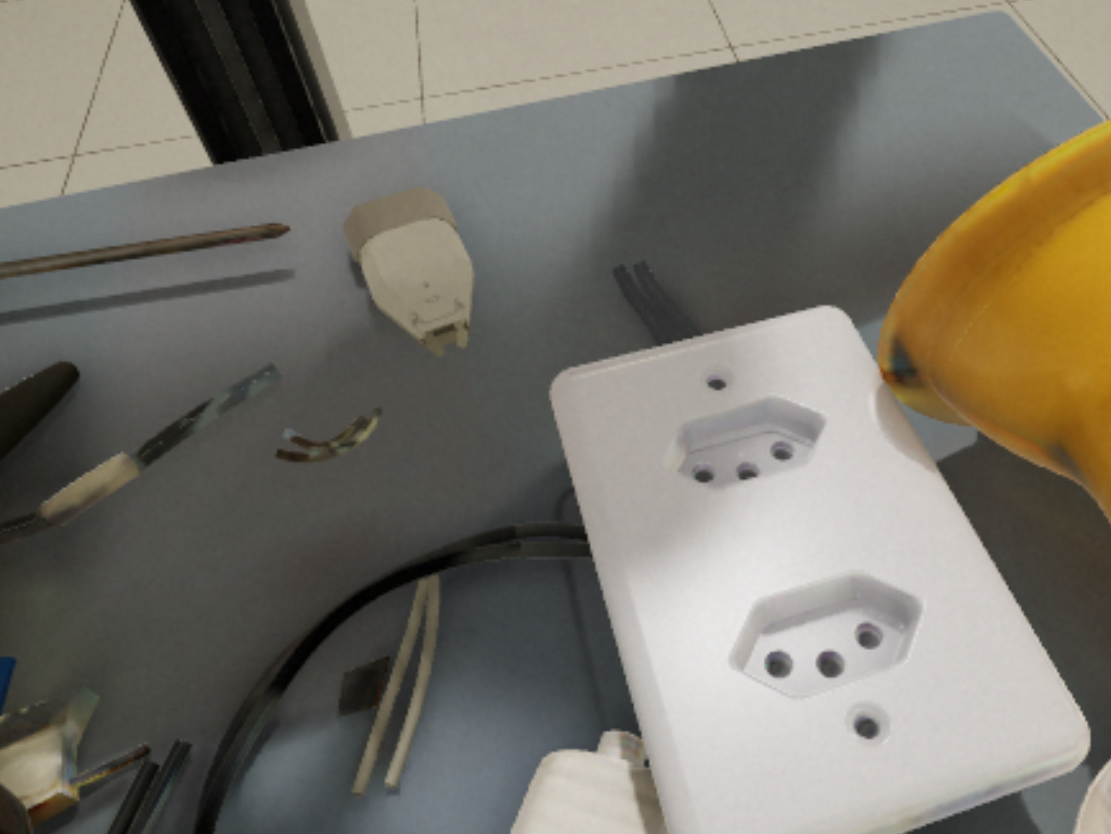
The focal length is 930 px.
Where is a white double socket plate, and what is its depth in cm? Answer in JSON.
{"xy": [786, 522], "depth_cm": 19.4}
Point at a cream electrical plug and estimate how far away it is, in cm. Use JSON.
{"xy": [419, 270], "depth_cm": 27.4}
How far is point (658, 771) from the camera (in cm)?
16.3
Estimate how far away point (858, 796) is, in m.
0.158
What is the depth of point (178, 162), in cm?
146.5
